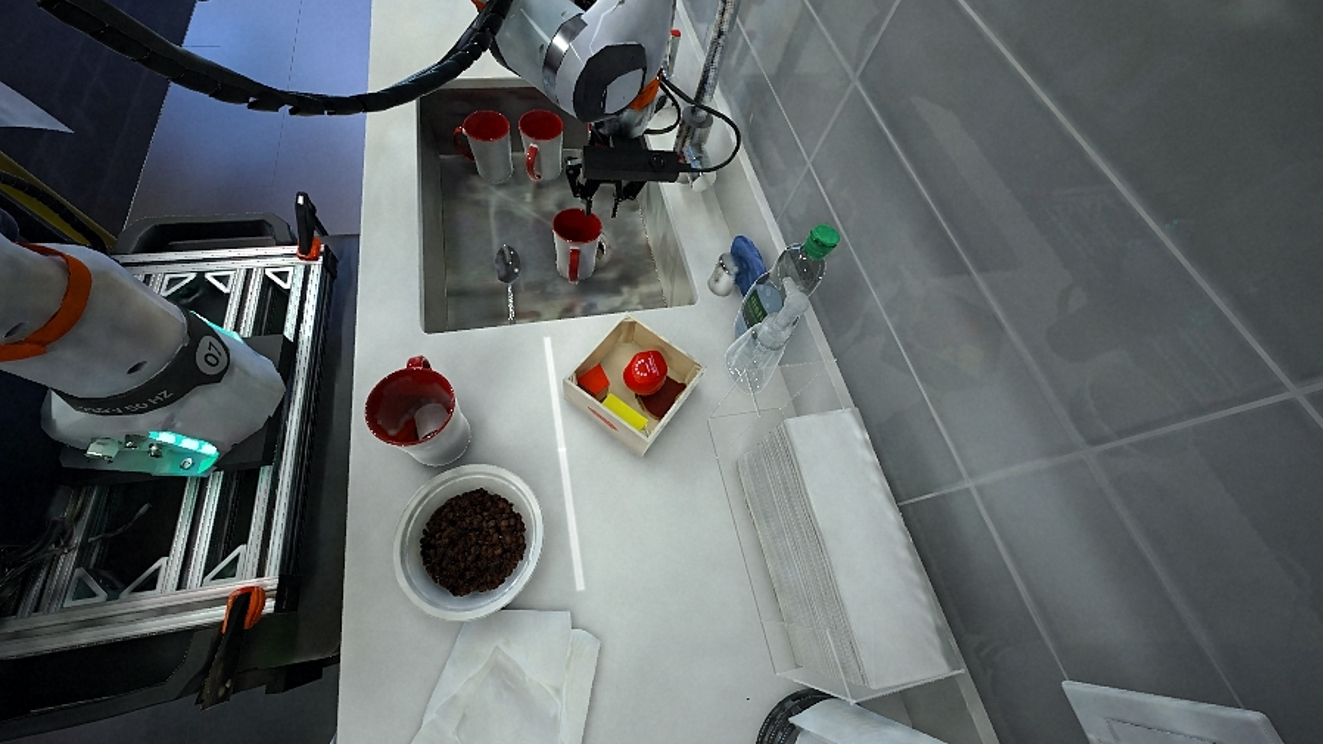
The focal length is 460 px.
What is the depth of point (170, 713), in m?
1.096
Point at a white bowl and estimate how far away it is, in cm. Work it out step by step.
Position in the image: (407, 545)
Edges: (416, 492), (518, 593)
Size in the image = √((518 - 416)² + (593 - 492)²) = 144 px
Physical size ≈ 15.4 cm
Distance from the camera = focal length · physical size / size in the image = 460 · 15.4 / 144 = 49.2 cm
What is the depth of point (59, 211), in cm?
58.4
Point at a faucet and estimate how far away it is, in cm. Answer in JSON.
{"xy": [727, 3], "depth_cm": 57.9}
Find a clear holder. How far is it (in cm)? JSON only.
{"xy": [780, 388], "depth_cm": 56.6}
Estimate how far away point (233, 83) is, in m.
0.228
